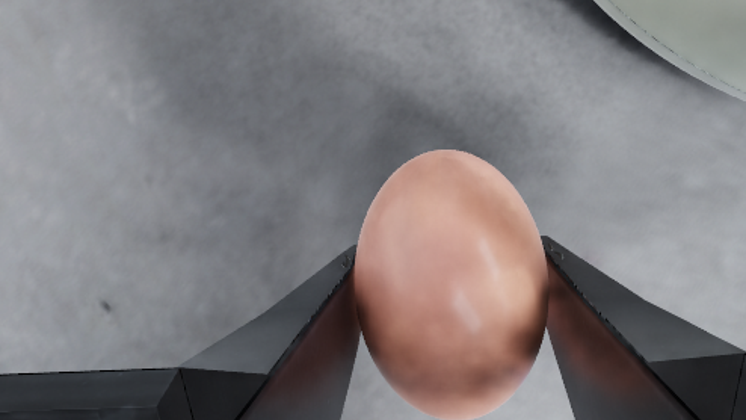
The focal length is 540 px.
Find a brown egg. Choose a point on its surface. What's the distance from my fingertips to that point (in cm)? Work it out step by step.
Where the fingertips would meet: at (449, 262), depth: about 13.4 cm
Brown egg: at (482, 336), depth: about 10.0 cm
Ahead = object depth - fingertip depth = 10.0 - 13.4 = -3.4 cm
Right of the fingertips: about 0.5 cm
Down from the fingertips: about 0.7 cm
Total distance = sqrt(ahead^2 + right^2 + down^2) = sqrt((-3.4)^2 + 0.5^2 + 0.7^2) = 3.5 cm
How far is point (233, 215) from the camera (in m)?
0.18
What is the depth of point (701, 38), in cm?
12.8
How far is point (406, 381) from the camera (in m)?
0.10
